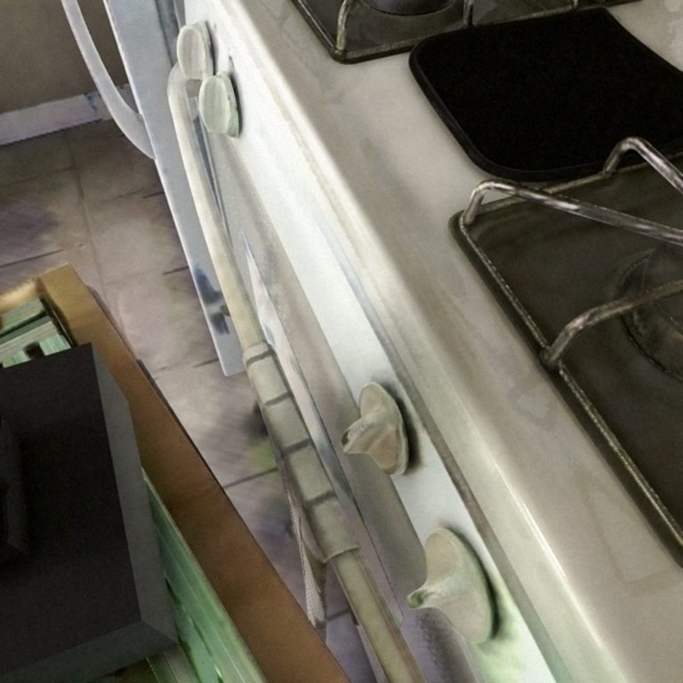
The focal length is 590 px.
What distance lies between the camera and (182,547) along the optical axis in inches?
12.20

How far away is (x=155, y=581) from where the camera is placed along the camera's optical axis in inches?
10.75

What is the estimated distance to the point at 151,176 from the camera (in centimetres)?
173.8

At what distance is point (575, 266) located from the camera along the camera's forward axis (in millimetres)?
354

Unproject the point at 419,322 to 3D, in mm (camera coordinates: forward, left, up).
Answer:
(293, -38, 9)

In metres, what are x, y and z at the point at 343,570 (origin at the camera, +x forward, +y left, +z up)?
(0.358, -0.001, -0.138)

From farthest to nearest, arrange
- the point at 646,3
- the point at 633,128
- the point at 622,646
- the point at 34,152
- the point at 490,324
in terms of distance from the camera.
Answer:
the point at 34,152
the point at 646,3
the point at 633,128
the point at 490,324
the point at 622,646

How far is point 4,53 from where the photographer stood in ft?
5.379

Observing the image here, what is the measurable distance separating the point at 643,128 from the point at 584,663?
31.7 cm

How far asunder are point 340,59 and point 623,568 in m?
0.384

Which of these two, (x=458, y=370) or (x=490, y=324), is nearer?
(x=458, y=370)

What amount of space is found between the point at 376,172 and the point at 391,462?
0.173m

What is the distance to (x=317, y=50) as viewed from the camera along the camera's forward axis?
0.452m

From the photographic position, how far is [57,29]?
164.6 centimetres

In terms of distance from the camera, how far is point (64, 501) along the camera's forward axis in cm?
25.6

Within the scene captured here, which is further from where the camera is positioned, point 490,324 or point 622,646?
point 490,324

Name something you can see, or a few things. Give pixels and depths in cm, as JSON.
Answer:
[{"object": "black slab", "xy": [513, 109], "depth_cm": 39.8}, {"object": "stove knob", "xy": [189, 44], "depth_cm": 55.5}, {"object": "grate", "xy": [340, 49], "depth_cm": 43.8}, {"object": "checked towel", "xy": [319, 508], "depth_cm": 37.6}]

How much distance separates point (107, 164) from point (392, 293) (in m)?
1.707
